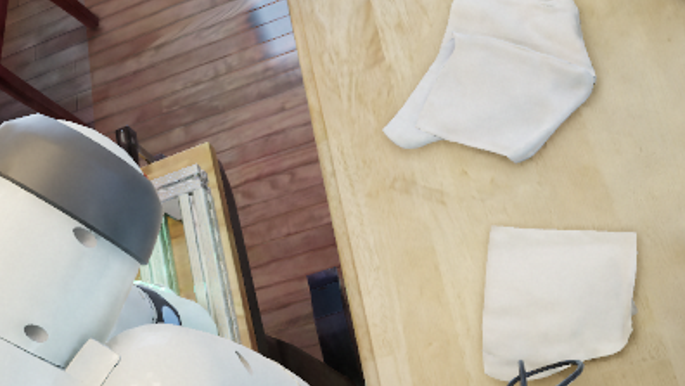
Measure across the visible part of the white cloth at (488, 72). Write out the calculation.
Physical span ~ 17.4 cm
Edge pixels: (441, 47), (567, 115)
Apparent span = sqrt((567 - 441)**2 + (115 - 47)**2) = 143 px
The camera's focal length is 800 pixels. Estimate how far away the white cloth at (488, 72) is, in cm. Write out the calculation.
Depth = focal length * physical span / apparent span = 800 * 17.4 / 143 = 97.3 cm
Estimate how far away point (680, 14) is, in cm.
88.1
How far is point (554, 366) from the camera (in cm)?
78.1
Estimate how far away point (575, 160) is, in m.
0.876
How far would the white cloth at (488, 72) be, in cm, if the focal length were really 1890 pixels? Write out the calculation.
Depth = focal length * physical span / apparent span = 1890 * 17.4 / 143 = 230.0 cm
